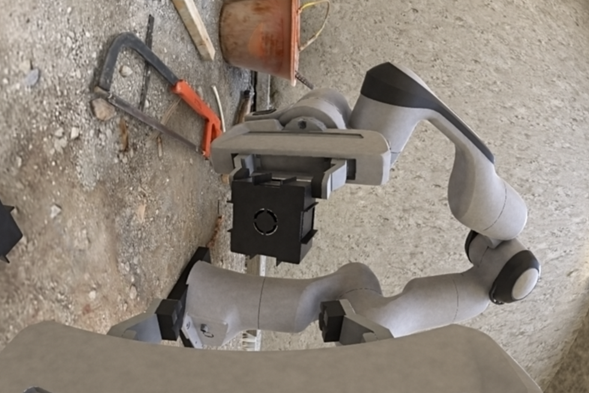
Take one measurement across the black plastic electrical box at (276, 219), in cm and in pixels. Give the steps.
Real span ≈ 7.6 cm
Edge pixels: (232, 219), (313, 220)
Span in the image = √((313 − 232)² + (220 − 219)²) = 81 px
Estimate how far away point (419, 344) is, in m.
0.08
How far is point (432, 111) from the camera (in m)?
0.32
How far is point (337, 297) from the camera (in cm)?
48.6
